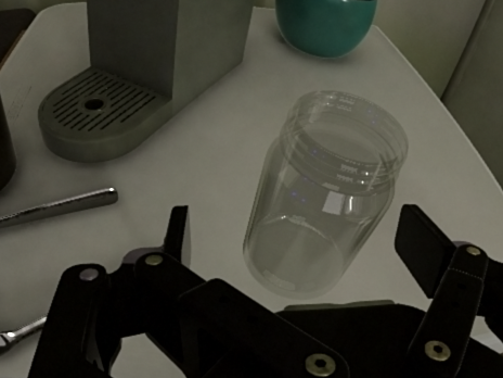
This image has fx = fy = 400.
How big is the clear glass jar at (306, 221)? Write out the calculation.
Real span ≈ 13.9 cm
Edges: (271, 292), (367, 99)
Span in the image = √((367 - 271)² + (292 - 99)²) = 216 px
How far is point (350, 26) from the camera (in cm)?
45.6
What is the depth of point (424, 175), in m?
0.39
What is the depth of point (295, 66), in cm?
49.1
